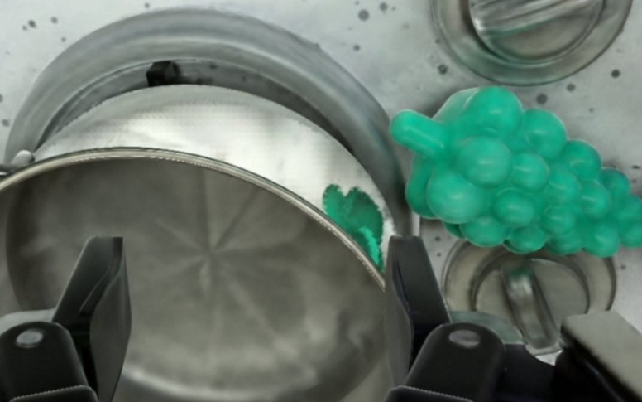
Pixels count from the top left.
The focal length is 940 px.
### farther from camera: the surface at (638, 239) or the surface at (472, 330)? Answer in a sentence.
I'd go with the surface at (638, 239).

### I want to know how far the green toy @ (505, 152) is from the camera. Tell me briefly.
Roughly 24.6 centimetres.

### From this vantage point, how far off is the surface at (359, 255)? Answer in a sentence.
The camera is 21.3 centimetres from the surface at (359, 255).

